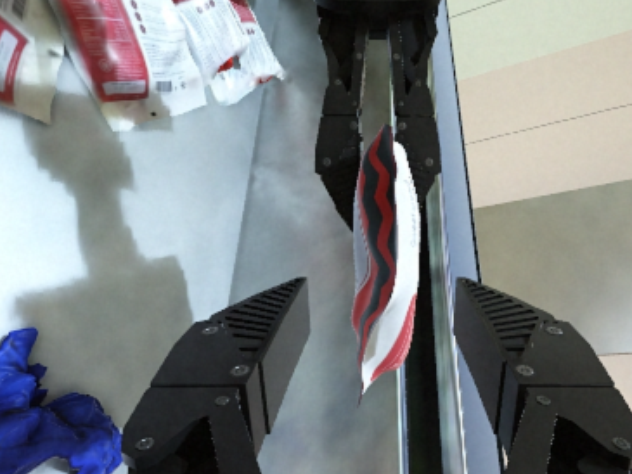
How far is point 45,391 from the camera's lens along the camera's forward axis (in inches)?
11.93

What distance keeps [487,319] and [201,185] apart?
0.450 metres

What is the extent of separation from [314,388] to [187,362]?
0.308 meters

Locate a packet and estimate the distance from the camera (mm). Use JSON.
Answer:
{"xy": [135, 47], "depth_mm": 432}

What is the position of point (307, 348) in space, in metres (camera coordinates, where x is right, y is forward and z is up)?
(-0.005, 0.411, -0.126)

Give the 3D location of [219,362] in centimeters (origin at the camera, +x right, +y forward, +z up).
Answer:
(-2.5, 10.5, -3.5)

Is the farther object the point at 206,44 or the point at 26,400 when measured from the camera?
the point at 206,44

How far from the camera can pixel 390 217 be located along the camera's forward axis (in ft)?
0.563

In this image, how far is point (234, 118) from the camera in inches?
23.49

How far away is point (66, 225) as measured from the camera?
1.198ft

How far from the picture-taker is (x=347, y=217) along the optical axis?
0.242 m

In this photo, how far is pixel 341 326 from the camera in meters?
0.401

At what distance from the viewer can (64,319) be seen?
34.7 centimetres

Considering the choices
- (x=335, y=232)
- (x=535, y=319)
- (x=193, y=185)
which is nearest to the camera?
(x=535, y=319)

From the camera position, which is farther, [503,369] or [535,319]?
[535,319]

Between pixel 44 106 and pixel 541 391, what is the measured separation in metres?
0.423

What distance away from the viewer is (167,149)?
47.6 centimetres

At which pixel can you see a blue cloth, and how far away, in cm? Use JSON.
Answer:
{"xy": [18, 443], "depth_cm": 27.8}

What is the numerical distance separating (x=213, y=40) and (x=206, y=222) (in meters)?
0.234
